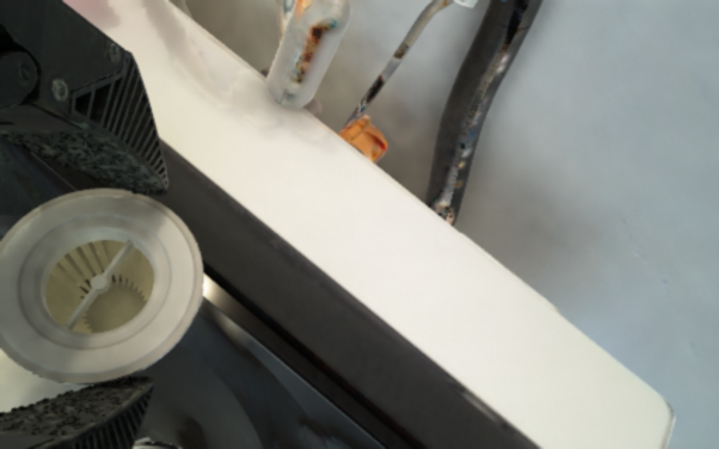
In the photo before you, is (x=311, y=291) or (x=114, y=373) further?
(x=311, y=291)

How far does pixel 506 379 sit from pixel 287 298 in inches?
5.59

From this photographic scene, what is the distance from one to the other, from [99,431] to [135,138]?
77mm

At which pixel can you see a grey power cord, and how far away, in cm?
(398, 56), 45.6 cm

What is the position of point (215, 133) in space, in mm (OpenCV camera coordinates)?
(-93, -59, 391)

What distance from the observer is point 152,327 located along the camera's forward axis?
0.182 m

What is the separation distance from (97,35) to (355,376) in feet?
0.794

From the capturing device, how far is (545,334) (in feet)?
1.293

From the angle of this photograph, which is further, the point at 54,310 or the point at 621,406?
the point at 621,406

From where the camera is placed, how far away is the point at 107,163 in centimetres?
16.9

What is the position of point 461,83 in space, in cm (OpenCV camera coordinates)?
(8.7, -12.1, 51.9)

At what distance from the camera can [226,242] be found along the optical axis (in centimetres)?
35.5

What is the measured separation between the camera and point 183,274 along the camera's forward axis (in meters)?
0.191

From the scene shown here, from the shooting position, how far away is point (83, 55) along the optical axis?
138mm

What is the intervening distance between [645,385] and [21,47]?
0.405m

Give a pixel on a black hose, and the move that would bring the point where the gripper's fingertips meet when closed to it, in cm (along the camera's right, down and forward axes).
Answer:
(471, 114), offset (16.8, -11.7, 32.8)

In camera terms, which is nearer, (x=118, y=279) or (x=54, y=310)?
(x=54, y=310)

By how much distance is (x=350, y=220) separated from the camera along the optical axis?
1.280ft

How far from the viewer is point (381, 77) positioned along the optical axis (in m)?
0.477
